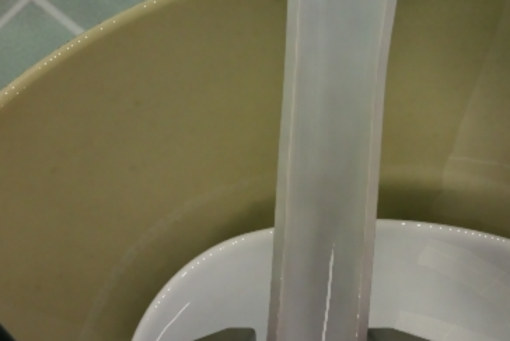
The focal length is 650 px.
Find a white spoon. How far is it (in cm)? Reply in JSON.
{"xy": [327, 89], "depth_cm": 8.9}
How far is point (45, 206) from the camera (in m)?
0.140
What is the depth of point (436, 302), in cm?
16.8
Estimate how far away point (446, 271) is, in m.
0.162
